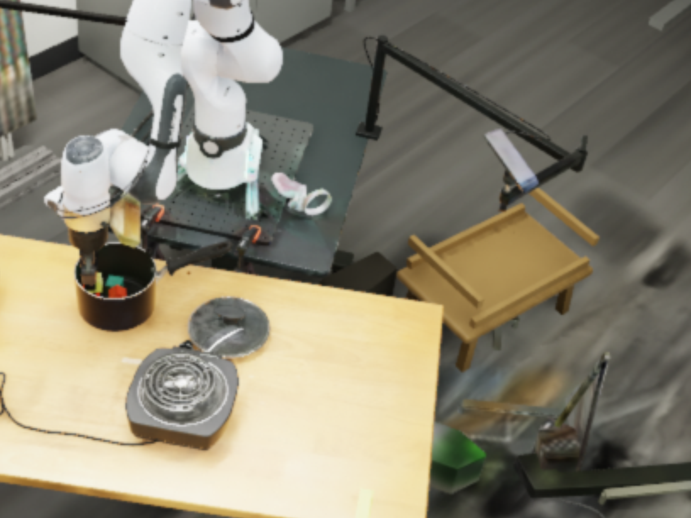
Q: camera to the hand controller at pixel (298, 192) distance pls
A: The hand controller at pixel (298, 192) lies at roughly 2.70 meters from the camera.
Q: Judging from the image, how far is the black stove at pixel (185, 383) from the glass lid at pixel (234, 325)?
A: As the crow flies, the black stove at pixel (185, 383) to the glass lid at pixel (234, 325) is 0.22 meters.
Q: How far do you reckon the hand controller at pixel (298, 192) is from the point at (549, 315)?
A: The actual distance between the hand controller at pixel (298, 192) and the point at (549, 315) is close to 1.21 meters.
